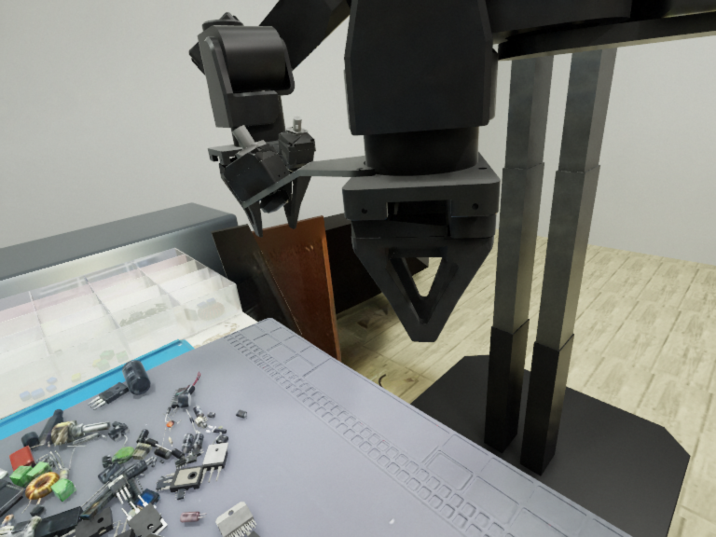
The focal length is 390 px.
Question: I'd like the distance from the camera to the grey electronic component at x=238, y=518.
Answer: 25cm

Question: camera to the power transistor at x=213, y=462 distance pls
Answer: 29cm

Question: What depth would a depth sensor at the camera report for the clear compartment box at x=94, y=328?
Answer: 45cm

Question: Which is the more faraway one, point x=585, y=408 or point x=197, y=534?
Answer: point x=585, y=408

